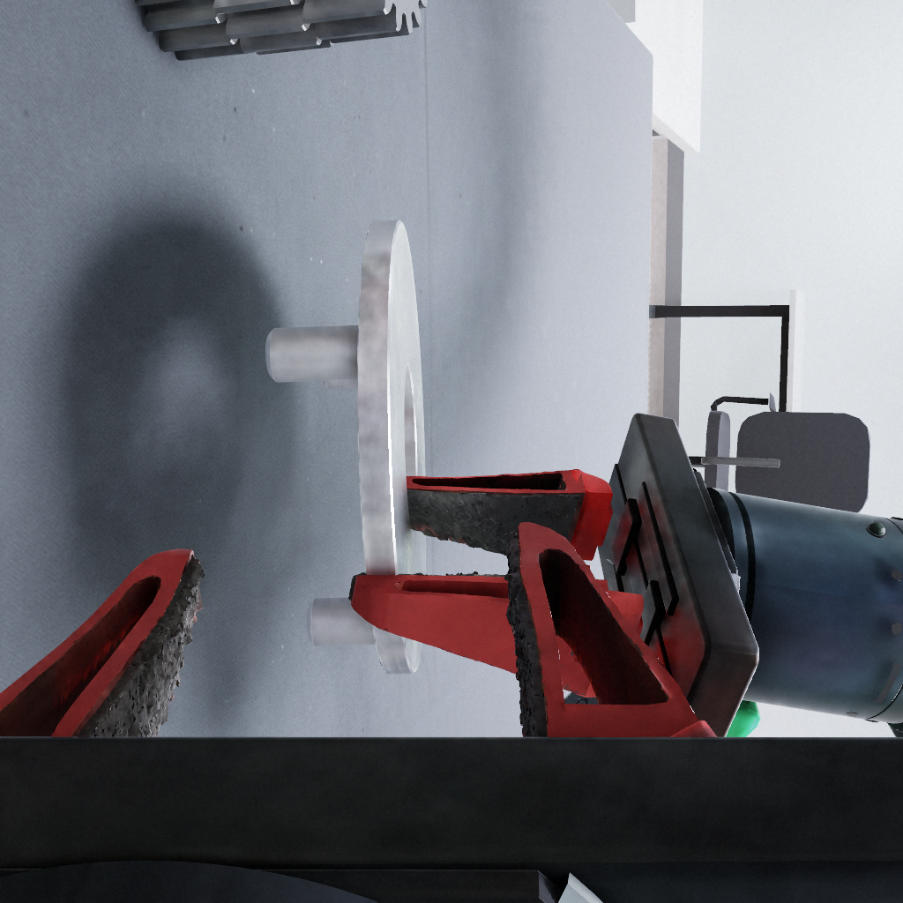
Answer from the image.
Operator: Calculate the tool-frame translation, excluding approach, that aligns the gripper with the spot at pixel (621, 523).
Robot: Go 64 mm right and 68 mm down.
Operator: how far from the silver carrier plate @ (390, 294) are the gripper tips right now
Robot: Around 133 mm, I'd say.
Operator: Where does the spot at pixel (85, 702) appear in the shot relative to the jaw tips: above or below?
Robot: The spot at pixel (85, 702) appears below the jaw tips in the shot.
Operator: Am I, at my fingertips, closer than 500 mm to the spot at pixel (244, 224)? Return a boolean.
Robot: true
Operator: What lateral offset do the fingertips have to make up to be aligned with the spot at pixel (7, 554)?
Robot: Close to 100 mm left.
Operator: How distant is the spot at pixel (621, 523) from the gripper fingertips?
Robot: It measures 177 mm.
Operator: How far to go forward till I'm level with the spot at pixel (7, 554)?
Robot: Close to 109 mm.
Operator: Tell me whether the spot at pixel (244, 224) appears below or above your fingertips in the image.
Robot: In the image, the spot at pixel (244, 224) is above the fingertips.
